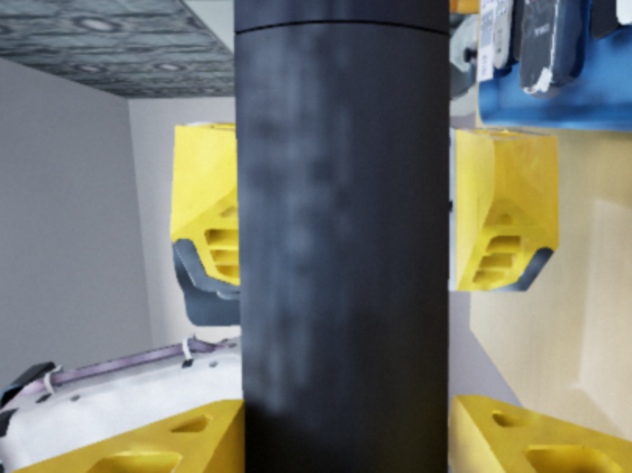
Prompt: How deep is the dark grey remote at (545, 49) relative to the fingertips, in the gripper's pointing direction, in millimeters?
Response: 269 millimeters.

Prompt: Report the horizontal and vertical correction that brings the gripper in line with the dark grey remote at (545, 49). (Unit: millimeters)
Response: 124 millimeters right and 29 millimeters up.

